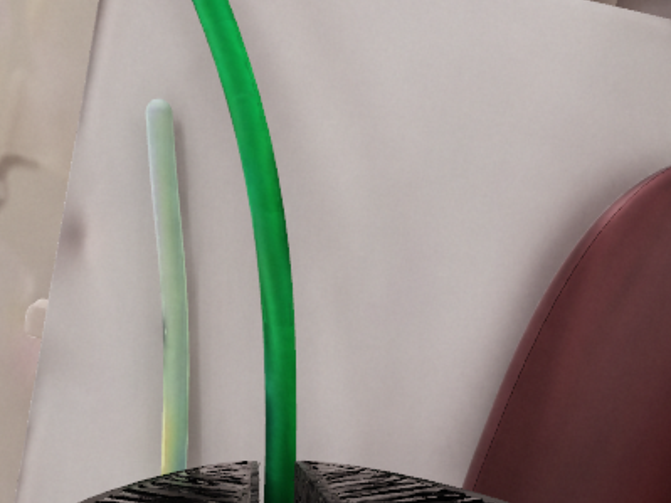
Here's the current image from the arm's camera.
Operator: What depth would a depth sensor at the camera report for the green strand at x=276, y=426? (Unit: inches)
Robot: 5.4
Operator: What's the depth of the mint strand at x=177, y=453 in this frame? (Unit: inches)
Robot: 6.8
Operator: Can you tell how far the surface at x=327, y=414 is from the camera? (Unit: inches)
Robot: 7.2
Operator: Where along the depth axis is the surface at x=451, y=394, counting from the camera? (Unit: inches)
Robot: 7.4
Operator: Taking depth into account, what's the distance between the green strand at x=276, y=426 and the mint strand at x=177, y=453? (Unit: inches)
Robot: 1.9
Operator: Along the viewing direction, how far away is the surface at x=298, y=130? (Unit: inches)
Robot: 6.9
Operator: When you look at this picture and think about how far things are from the camera, which would you say is nearer, the surface at x=327, y=473 or the surface at x=300, y=344?
Robot: surface at x=327, y=473
